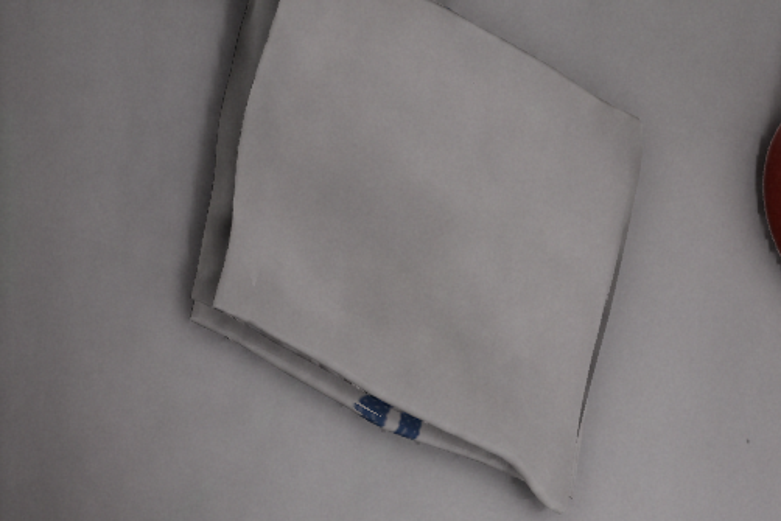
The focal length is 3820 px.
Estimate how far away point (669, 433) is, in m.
1.337
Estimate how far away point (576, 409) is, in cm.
128.6
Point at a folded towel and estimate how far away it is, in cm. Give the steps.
Location: (397, 249)
Opposite edges: (372, 422), (457, 12)
Size in pixels = √((457 - 372)² + (422 - 12)²) = 419 px
Real size ≈ 14.1 cm
Distance from the camera = focal length · real size / size in pixels = 3820 · 14.1 / 419 = 128.5 cm
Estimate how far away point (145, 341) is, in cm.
118.2
